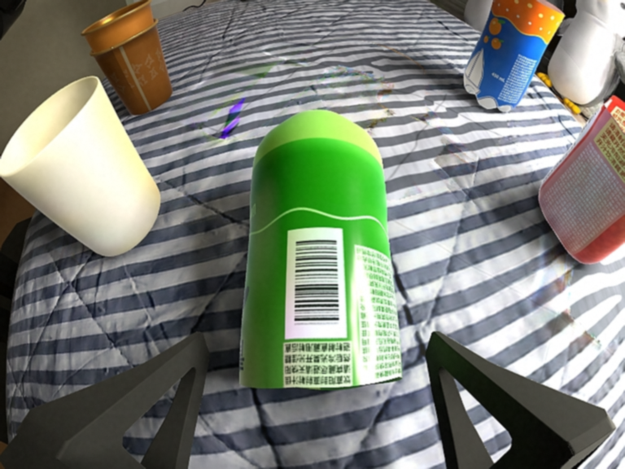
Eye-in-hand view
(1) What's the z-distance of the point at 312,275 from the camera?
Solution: around 3.4 inches
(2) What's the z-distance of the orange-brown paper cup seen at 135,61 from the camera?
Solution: around 7.2 inches
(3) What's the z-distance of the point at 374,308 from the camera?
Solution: around 3.4 inches
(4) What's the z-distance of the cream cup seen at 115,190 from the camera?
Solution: around 4.9 inches
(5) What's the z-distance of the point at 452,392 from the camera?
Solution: around 3.4 inches
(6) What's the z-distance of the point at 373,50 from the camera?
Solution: around 11.2 inches
